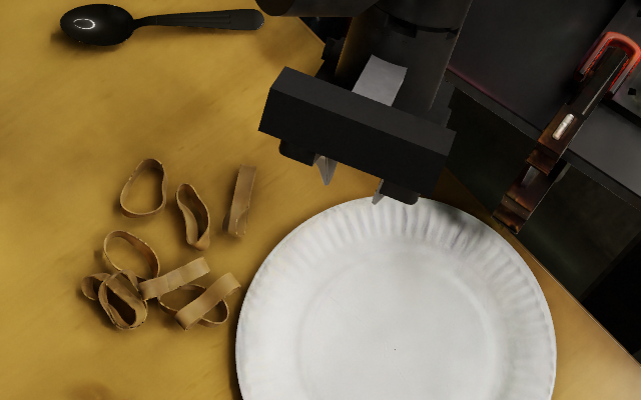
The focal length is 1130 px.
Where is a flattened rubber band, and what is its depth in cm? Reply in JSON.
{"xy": [210, 298], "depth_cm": 80.9}
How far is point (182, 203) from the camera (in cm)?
85.3
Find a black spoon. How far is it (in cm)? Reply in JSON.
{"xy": [90, 23], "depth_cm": 89.4}
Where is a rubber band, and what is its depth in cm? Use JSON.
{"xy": [203, 245], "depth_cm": 83.2}
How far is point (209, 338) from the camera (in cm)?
82.0
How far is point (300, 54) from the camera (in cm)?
89.2
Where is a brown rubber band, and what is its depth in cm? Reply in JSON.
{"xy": [159, 166], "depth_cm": 85.6}
